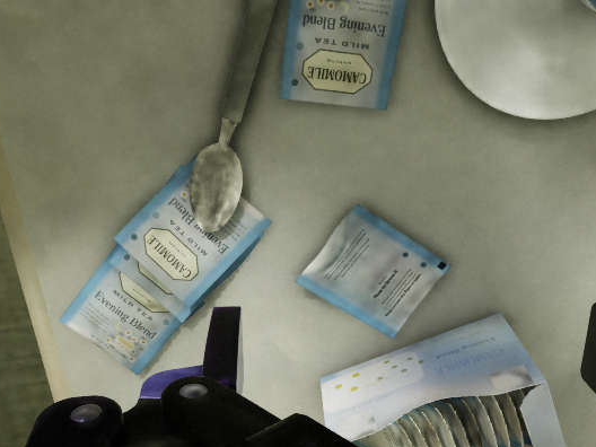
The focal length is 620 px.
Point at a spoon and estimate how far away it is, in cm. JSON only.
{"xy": [217, 169], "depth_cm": 37.8}
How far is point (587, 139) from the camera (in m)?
0.378
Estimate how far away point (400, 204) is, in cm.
39.3
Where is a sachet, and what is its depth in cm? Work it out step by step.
Position in the image: (95, 313)
Opposite edges: (88, 280), (169, 337)
Span in pixels = √((169 - 88)² + (337 - 280)²) = 99 px
Physical span ≈ 6.6 cm
Depth = focal length · physical span / span in pixels = 620 · 6.6 / 99 = 41.3 cm
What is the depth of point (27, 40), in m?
0.356
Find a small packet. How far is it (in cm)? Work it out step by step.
Position in the image: (356, 277)
Opposite edges: (347, 312), (400, 232)
Span in pixels = √((400 - 347)² + (312 - 232)²) = 96 px
Physical span ≈ 6.5 cm
Depth = focal length · physical span / span in pixels = 620 · 6.5 / 96 = 42.0 cm
